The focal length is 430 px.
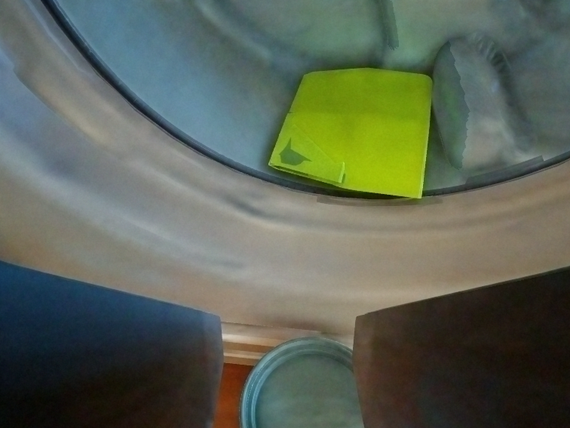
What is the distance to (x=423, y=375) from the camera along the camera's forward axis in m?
0.045

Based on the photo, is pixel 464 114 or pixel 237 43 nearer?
pixel 464 114

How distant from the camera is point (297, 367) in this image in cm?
20.0

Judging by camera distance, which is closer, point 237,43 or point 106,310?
point 106,310

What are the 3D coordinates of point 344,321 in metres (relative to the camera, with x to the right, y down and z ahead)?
(0.029, 0.053, 0.209)

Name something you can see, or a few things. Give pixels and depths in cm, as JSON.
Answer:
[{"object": "light green cloth", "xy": [363, 151], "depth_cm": 19.1}]

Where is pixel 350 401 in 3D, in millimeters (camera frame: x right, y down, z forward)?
(30, 84, 192)

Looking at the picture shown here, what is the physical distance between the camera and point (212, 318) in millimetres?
73

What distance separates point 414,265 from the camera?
19.1cm

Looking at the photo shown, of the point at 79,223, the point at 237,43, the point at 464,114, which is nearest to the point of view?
the point at 79,223

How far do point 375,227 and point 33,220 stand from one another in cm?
14.1

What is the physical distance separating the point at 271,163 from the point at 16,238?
0.358ft

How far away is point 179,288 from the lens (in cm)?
19.8

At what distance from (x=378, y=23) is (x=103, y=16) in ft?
0.438

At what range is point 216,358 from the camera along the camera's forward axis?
7.7 centimetres

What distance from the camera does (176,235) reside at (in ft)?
0.590

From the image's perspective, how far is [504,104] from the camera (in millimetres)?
195

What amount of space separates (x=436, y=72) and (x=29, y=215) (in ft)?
0.637
